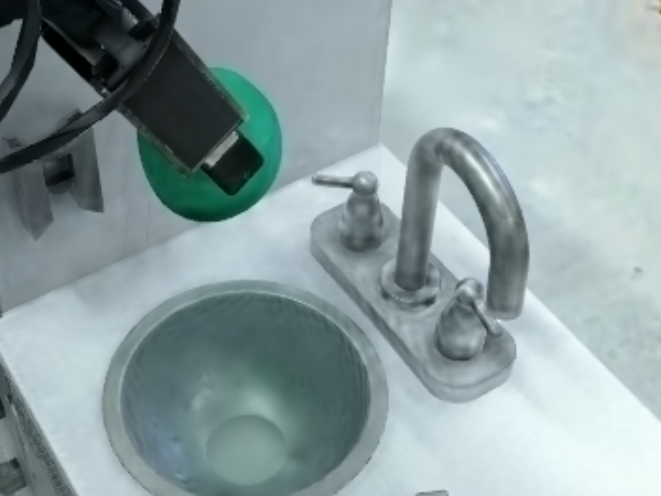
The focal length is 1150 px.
Could you tell me how far apart pixel column 79, row 356 and the faucet spout at column 447, row 153 really are? Answer in millimetres. Number only. -> 259
For this image, determine the depth of the toy sink bowl at column 213, row 378. Answer in millimetres. Number only. -> 736
Tell me the distance from the camera to pixel column 350, row 309. Answer in millimetres. Number only. -> 716
Estimate, in the real 3D scene, the distance from the toy sink bowl at column 213, row 378 to pixel column 273, row 263. Answer in millimetres. Number only. -> 82
How far into the scene is pixel column 485, row 252, counting from the camera? Answer in millimetres. Number only. -> 751
